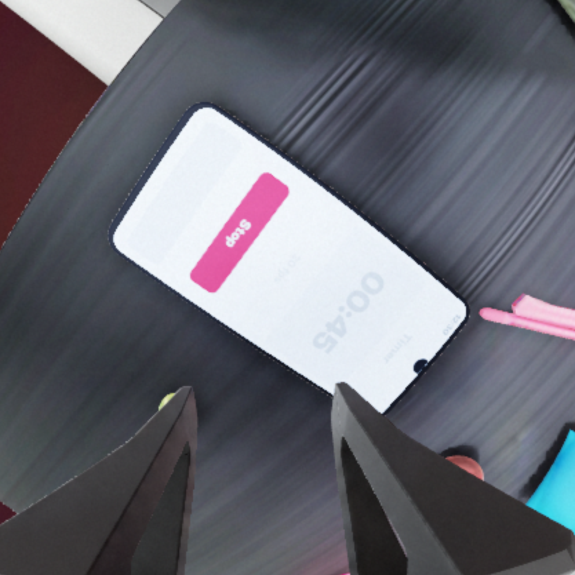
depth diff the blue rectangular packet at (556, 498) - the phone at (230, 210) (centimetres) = 4
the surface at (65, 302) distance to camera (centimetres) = 17
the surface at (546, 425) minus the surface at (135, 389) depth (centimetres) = 3
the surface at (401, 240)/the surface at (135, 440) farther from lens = surface at (401, 240)
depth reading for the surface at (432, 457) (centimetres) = 7
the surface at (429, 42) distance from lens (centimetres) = 15
